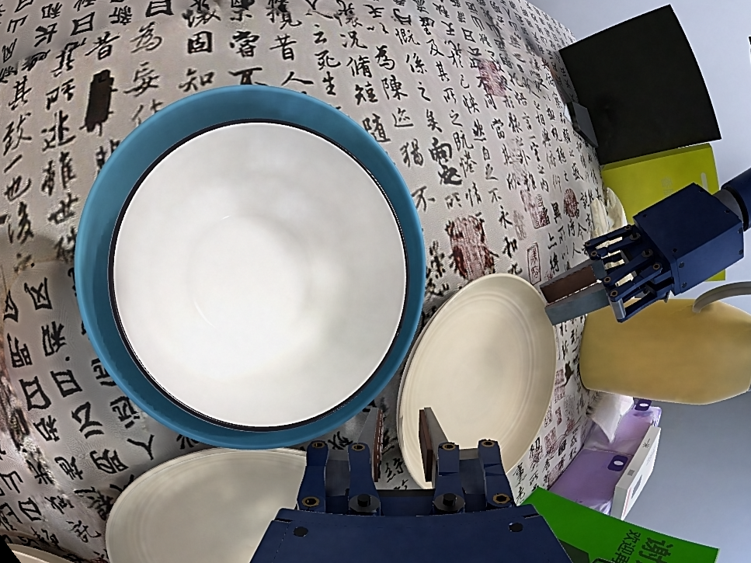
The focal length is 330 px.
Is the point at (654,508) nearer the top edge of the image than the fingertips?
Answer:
no
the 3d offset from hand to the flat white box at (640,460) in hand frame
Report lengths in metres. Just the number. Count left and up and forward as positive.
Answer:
(-0.330, -0.162, 0.120)
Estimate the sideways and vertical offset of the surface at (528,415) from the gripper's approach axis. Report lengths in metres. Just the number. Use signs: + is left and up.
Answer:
(-0.133, -0.049)
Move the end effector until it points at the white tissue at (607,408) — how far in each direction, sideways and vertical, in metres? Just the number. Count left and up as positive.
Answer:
(-0.316, -0.107)
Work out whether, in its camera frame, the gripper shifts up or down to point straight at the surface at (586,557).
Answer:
down
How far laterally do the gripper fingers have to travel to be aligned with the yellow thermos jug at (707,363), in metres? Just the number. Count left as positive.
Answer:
-0.346
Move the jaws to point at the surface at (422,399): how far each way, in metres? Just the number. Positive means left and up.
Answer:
(-0.017, 0.001)
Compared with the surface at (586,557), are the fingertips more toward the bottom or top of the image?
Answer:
top
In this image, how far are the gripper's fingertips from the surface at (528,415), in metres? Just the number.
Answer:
0.177
